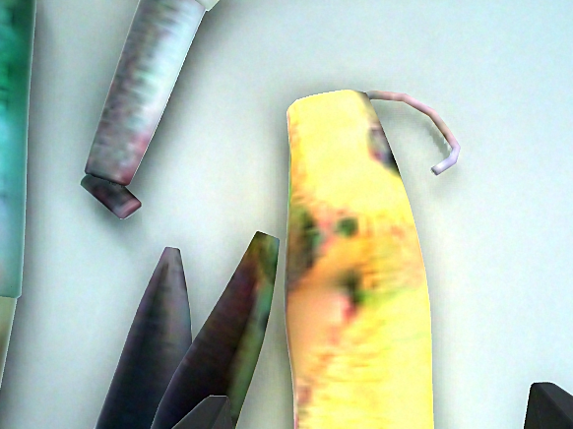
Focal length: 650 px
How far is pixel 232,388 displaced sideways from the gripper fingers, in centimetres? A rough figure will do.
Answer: 2 centimetres left
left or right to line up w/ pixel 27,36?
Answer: Left
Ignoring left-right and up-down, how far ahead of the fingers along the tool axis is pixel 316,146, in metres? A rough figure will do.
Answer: Roughly 0.04 metres
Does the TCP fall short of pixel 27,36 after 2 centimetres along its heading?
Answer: Yes
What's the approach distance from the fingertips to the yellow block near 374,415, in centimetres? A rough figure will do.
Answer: Roughly 1 centimetre
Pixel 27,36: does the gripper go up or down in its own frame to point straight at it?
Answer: Up
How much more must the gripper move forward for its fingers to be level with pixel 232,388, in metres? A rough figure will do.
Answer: Roughly 0.01 metres
